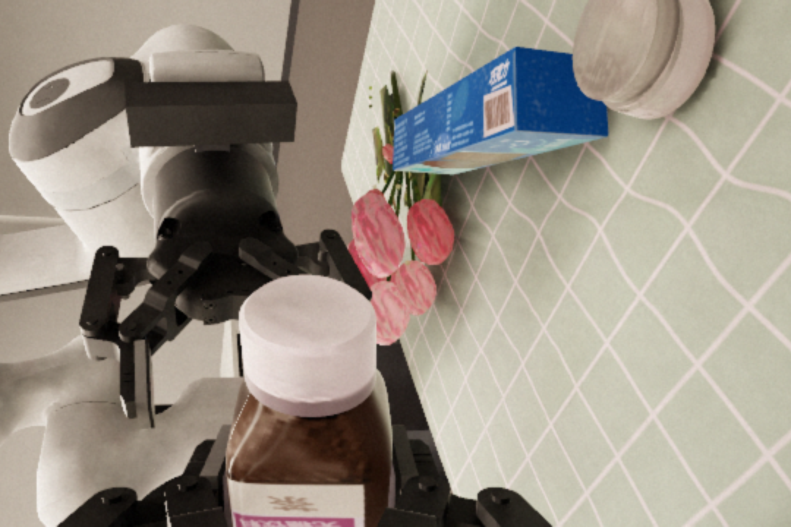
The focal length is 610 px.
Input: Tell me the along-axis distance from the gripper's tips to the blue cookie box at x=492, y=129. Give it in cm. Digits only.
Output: 18.7
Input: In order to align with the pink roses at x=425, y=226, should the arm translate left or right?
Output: right
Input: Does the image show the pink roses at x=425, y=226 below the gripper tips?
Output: no
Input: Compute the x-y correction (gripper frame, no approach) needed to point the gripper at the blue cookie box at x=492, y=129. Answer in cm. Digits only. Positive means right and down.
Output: (+10.3, -11.7)
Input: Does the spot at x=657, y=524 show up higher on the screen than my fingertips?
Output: no
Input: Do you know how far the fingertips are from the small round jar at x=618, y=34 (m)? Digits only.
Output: 0.246
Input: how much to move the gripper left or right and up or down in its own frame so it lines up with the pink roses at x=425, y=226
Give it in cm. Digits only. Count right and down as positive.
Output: (+8.5, -4.3)
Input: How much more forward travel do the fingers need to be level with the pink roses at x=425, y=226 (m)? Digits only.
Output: 0.331
